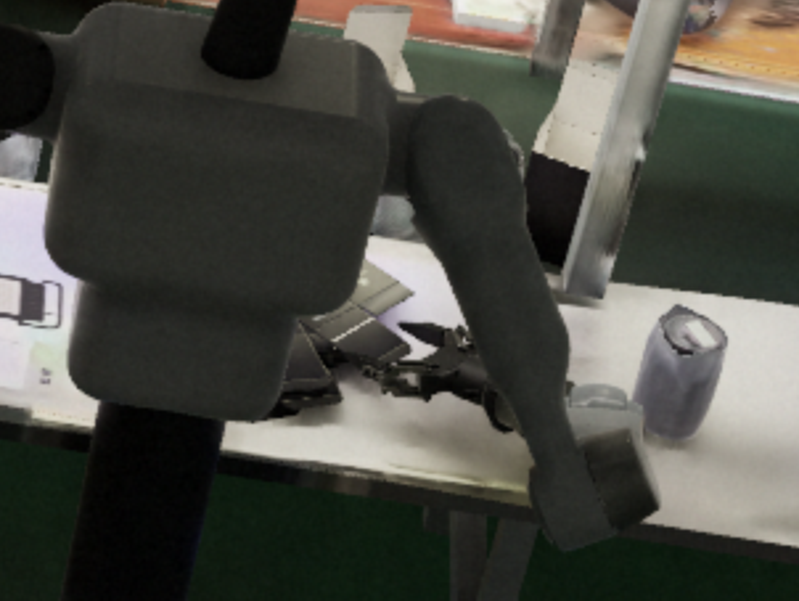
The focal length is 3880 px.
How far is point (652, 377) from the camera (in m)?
4.194
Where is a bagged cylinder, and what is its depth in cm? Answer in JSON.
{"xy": [678, 398], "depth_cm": 418.7}
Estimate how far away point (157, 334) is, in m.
3.739
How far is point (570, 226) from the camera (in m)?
4.454
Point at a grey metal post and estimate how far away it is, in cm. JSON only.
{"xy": [593, 260], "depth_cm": 439.0}
